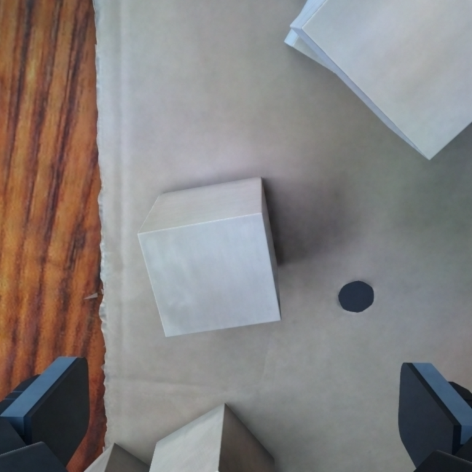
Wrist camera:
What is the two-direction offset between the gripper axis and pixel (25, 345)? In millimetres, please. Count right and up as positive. [-150, -59]
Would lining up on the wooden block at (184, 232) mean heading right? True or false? false
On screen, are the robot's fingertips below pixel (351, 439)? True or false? false
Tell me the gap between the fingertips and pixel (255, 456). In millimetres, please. 224
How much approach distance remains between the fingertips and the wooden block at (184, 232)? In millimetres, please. 98
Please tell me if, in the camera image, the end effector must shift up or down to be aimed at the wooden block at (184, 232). up
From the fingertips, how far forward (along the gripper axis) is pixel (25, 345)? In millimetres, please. 193
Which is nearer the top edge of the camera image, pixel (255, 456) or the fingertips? the fingertips
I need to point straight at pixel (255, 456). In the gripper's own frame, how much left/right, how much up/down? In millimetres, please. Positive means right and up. [5, -130]
